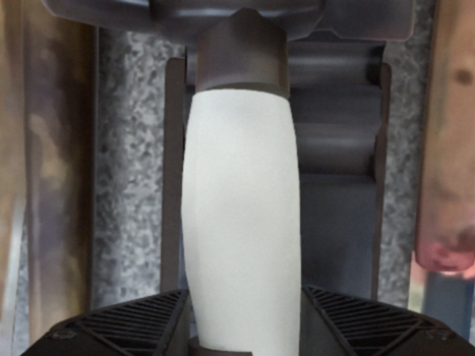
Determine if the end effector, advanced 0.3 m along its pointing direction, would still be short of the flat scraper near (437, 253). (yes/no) No.
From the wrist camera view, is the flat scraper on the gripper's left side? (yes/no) No.
